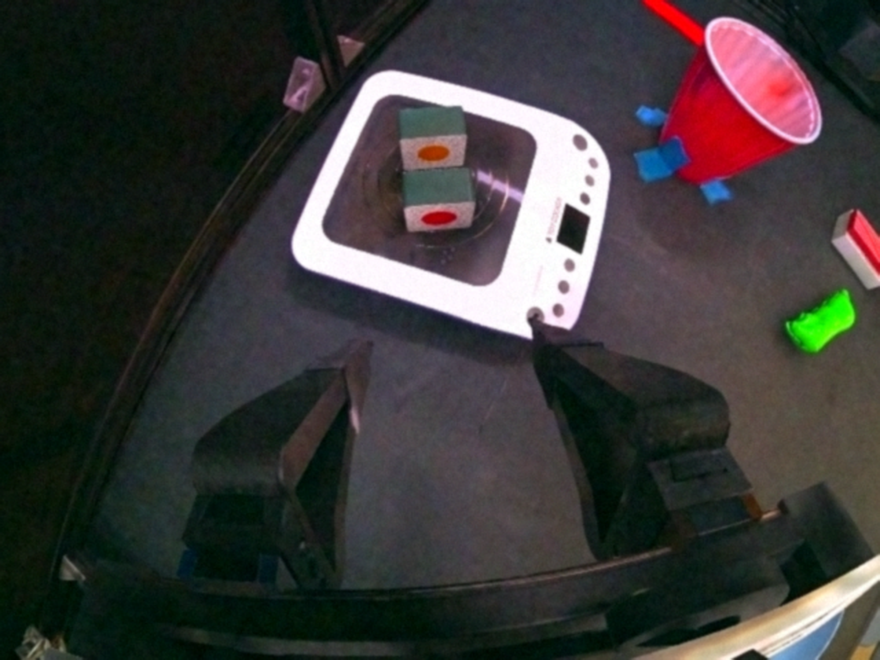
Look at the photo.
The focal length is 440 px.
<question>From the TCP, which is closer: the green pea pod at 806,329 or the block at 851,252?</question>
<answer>the green pea pod</answer>
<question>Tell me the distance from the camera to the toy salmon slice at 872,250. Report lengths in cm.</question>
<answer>26.3 cm</answer>
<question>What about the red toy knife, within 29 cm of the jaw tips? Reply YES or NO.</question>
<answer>NO</answer>
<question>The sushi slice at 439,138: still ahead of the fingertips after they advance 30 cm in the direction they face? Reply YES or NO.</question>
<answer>NO</answer>
